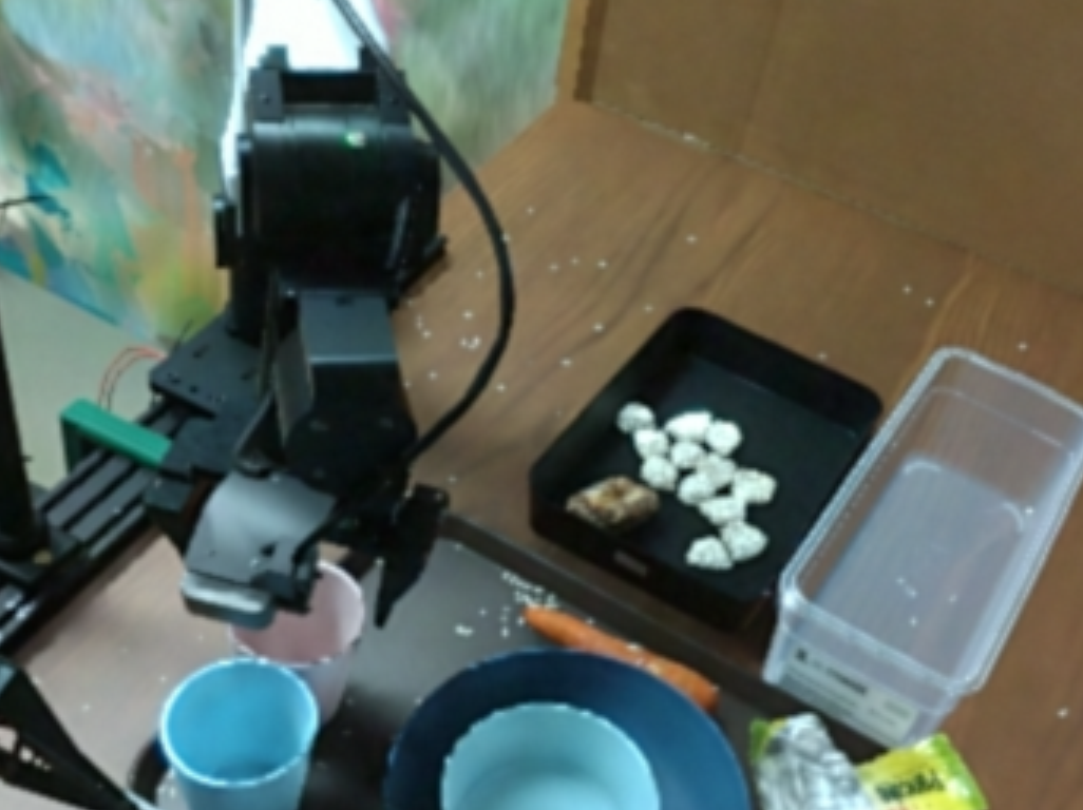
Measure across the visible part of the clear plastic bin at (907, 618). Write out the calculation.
Physical span ≈ 13.5 cm
Edges: (832, 500), (1025, 596)
Span in pixels = √((1025 - 832)² + (596 - 500)²) = 216 px
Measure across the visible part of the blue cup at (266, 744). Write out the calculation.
Physical span ≈ 7.1 cm
Edges: (176, 775), (316, 728)
Span in pixels = √((316 - 176)² + (775 - 728)²) = 148 px
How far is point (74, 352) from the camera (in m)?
2.072
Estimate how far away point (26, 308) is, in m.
2.121
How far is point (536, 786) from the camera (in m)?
0.806
